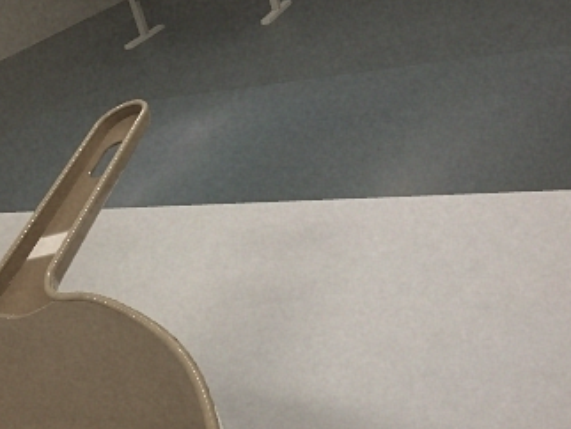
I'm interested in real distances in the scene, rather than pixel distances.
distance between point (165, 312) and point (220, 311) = 3.6cm
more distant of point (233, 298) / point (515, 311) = point (233, 298)
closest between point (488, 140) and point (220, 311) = point (220, 311)
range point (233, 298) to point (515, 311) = 15.1cm
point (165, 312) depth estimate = 34.3cm
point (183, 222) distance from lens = 43.4cm
